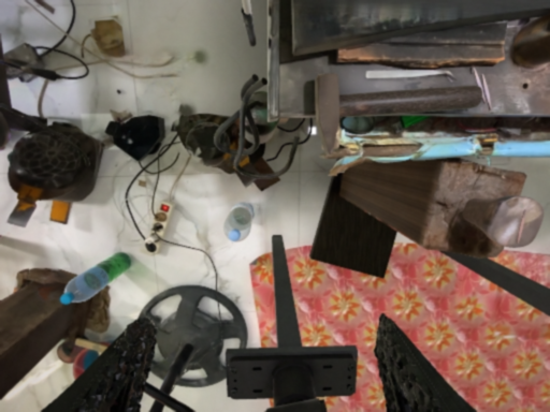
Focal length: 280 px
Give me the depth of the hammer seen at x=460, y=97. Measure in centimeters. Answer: 36.1 cm.
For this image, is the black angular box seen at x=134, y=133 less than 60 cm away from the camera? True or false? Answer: False.
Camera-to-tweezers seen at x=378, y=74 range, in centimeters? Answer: 37.5 cm.
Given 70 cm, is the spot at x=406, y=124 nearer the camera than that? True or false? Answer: True.
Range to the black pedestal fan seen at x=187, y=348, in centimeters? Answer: 110.1 cm.
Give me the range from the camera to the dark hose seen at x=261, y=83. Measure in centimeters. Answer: 42.0 cm.
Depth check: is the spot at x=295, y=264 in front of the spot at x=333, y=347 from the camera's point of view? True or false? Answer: False.
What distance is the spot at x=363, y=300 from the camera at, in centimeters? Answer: 118.4 cm.
